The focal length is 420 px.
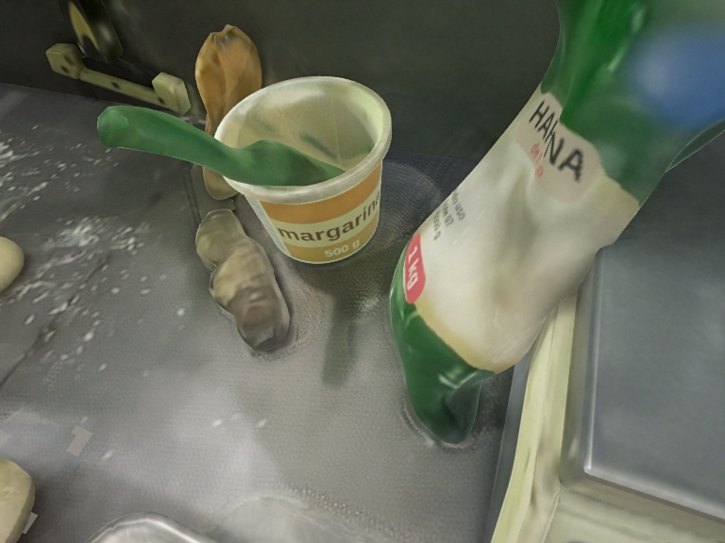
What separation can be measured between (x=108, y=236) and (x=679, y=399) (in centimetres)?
39.8

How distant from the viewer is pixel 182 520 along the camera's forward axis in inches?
9.17

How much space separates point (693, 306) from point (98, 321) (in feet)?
1.161

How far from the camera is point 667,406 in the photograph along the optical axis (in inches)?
4.94

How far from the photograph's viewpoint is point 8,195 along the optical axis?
402mm

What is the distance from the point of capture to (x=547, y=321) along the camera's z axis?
0.187 meters

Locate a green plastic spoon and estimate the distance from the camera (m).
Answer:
(177, 135), 0.164 m

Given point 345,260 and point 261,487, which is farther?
point 345,260

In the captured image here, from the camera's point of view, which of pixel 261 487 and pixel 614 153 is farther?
pixel 261 487

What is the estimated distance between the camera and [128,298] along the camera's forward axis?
0.322 m

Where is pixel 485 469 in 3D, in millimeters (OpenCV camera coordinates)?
(68, 109, 231)

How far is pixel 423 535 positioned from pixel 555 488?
0.350 feet

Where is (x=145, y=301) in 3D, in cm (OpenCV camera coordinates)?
(-16.5, 2.3, 31.9)

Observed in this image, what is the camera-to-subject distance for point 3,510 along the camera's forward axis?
0.219m

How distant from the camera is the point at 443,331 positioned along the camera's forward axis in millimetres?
208

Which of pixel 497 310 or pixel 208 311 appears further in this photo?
pixel 208 311

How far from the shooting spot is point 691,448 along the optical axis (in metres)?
0.119

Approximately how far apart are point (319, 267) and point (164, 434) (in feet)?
0.496
